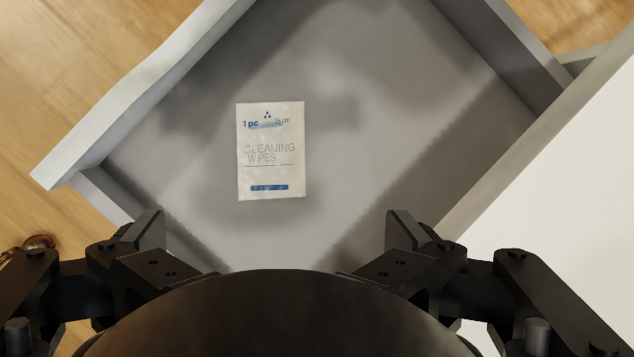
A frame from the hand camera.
Next: the spot at (531, 47) or the spot at (485, 96), which is closer to the camera?
The spot at (531, 47) is in front.
How far into the scene is the small cleaning wipe sachet located at (264, 158), counting from the camera?
It's roughly 414 mm from the lens.
What's the range from the camera to the spot at (315, 21)?
It's roughly 415 mm from the lens.
I need to know if the spot at (158, 11) is closer than 400 mm to the camera. (Y/N)
N
So how far away from us is the spot at (214, 277) in this picture?
Somewhere near 70 mm.
Is the spot at (361, 284) out past 90 mm from the camera? (Y/N)
N
What's the camera's distance to the spot at (254, 142)?
I'd estimate 410 mm.
